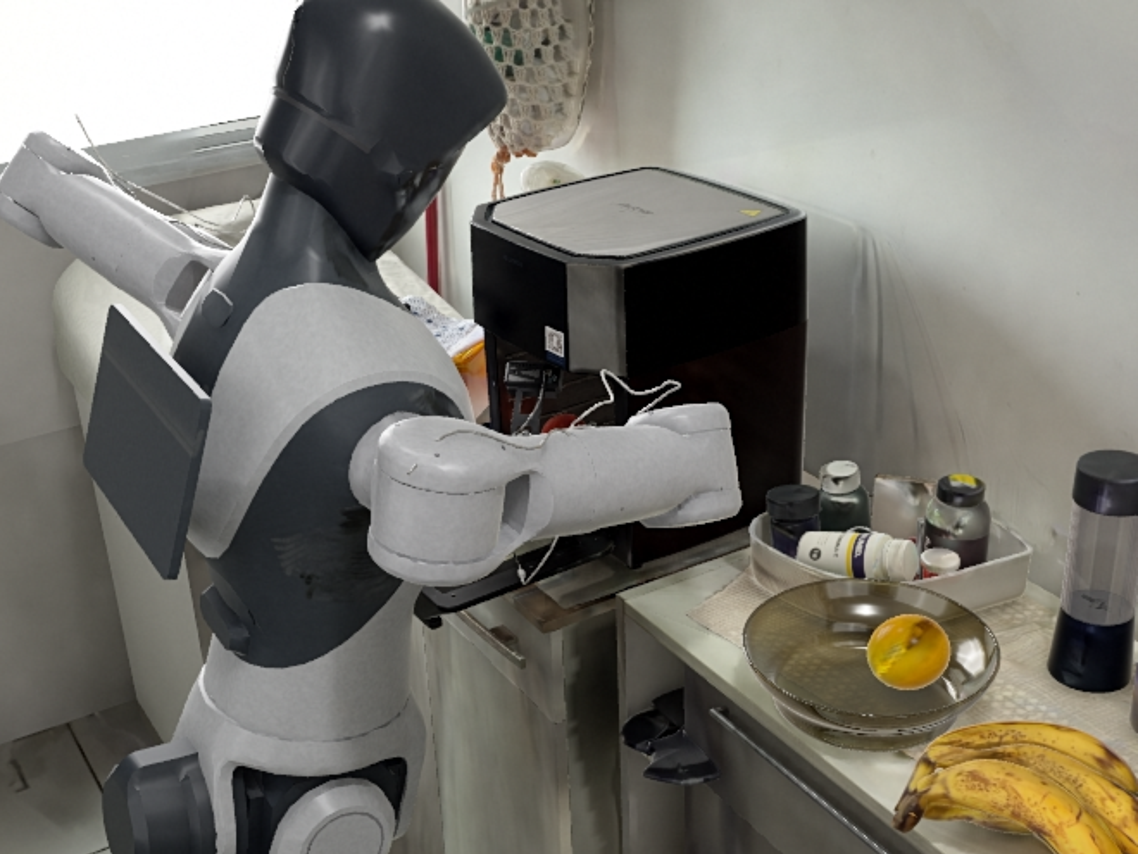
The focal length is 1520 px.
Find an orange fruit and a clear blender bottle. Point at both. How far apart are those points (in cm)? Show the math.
Orange fruit: at (916, 644), depth ≈ 149.9 cm
Clear blender bottle: at (1088, 656), depth ≈ 150.8 cm
Gap across the image ≈ 17.5 cm
Depth gap = 150.8 − 149.9 = 0.9 cm
Distance = √(gap across the image² + depth gap²) = √(17.5² + 0.9²) = 17.5 cm
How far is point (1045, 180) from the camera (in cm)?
156.0
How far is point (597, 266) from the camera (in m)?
1.654
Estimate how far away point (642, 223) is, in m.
1.766
